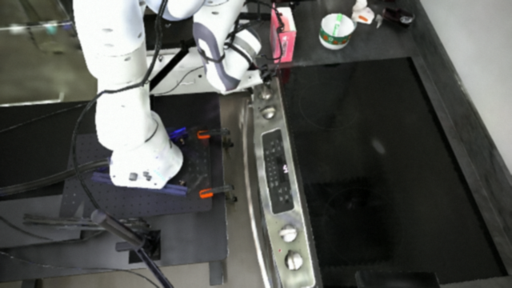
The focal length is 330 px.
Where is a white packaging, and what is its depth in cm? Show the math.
Pixel: (365, 17)
Endpoints: (352, 9), (373, 13)
Size in the image = √((373 − 352)² + (13 − 9)²) = 21 px
Real size ≈ 9.0 cm
Depth = focal length × real size ÷ size in the image = 330 × 9.0 ÷ 21 = 141.4 cm
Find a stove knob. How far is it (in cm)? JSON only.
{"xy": [289, 236], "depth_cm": 94.4}
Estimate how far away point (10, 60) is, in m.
1.456
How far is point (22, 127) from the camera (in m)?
1.143
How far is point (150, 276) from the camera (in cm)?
175.1
